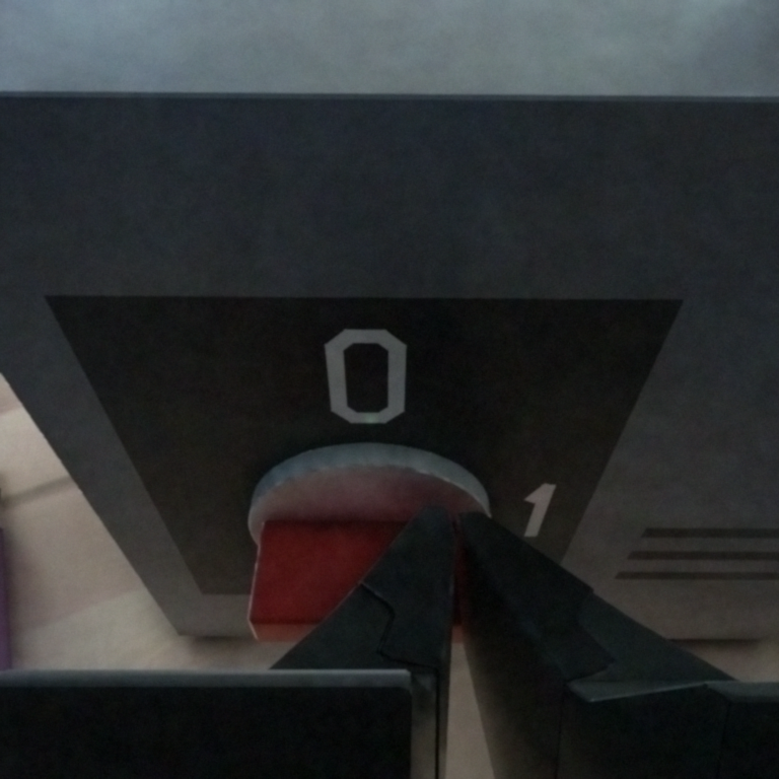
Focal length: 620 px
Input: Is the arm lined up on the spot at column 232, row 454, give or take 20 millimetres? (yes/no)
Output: No
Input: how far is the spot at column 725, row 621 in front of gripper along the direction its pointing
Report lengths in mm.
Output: Something like 45 millimetres.
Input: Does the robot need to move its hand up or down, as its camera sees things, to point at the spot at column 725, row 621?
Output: Go down to aim at the spot at column 725, row 621.
